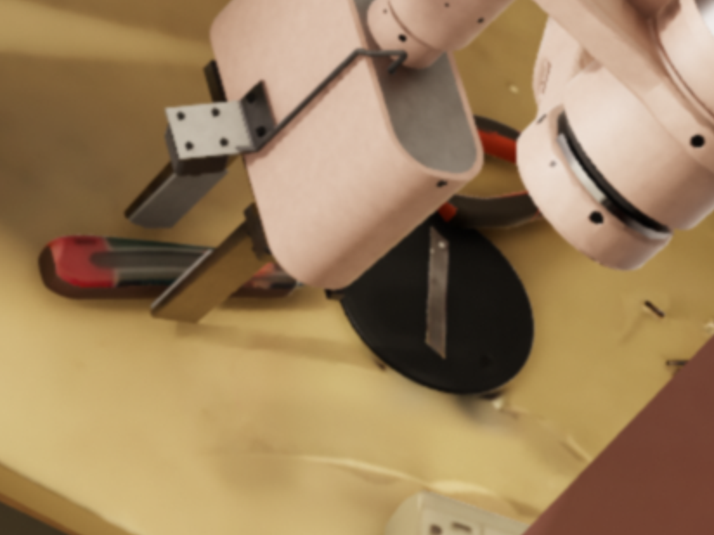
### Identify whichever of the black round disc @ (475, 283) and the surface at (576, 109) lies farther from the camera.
the black round disc @ (475, 283)

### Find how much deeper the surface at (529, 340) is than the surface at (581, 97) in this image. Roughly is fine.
around 0.6 metres

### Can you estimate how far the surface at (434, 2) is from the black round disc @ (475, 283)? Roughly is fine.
around 0.3 metres

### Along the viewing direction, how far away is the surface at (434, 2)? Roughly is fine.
around 2.0 metres

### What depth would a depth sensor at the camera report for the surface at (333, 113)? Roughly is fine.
around 2.0 metres

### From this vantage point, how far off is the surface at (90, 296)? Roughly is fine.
around 2.1 metres

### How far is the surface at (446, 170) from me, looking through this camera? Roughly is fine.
around 2.0 metres

